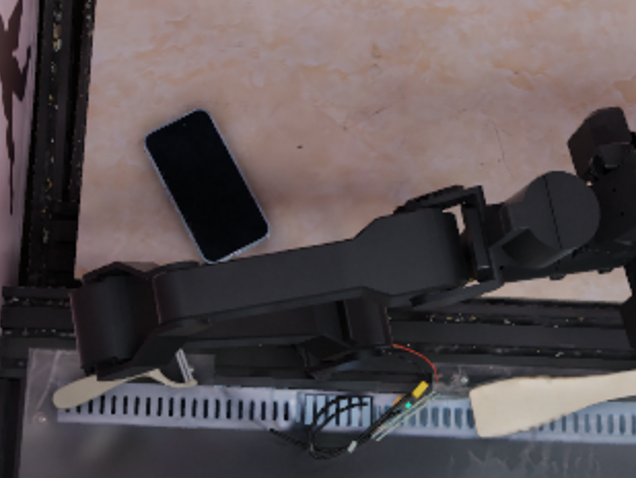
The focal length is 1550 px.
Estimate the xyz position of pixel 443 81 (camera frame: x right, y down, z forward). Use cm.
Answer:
(12.7, -15.9, 157.3)

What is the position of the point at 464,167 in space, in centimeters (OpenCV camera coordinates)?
(14.5, -7.1, 155.4)

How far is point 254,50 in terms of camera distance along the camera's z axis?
61.87 inches

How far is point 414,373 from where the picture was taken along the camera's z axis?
4.947 feet

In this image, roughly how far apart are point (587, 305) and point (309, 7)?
409 millimetres

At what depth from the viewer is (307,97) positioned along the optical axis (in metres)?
1.56

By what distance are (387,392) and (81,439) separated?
29.7 centimetres

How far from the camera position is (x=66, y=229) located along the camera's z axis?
153.5cm

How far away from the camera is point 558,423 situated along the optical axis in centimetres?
150.1

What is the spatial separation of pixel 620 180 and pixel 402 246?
0.549 ft

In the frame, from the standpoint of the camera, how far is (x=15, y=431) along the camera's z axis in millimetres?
1478

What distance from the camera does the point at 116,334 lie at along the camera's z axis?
1183 mm

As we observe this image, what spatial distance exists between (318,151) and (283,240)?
9.7cm

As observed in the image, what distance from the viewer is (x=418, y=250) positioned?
1.14 meters
